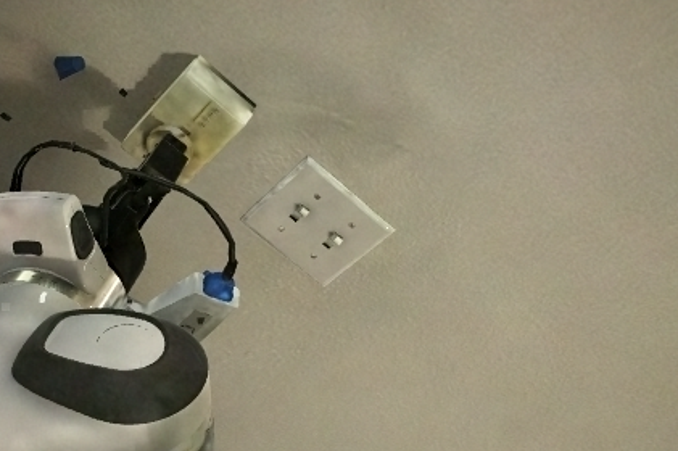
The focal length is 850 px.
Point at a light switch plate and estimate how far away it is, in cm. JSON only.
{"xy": [335, 208], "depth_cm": 85.5}
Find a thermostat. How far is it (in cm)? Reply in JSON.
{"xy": [208, 126], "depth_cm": 77.9}
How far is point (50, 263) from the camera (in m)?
0.574
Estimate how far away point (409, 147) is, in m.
0.805
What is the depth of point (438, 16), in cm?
72.7
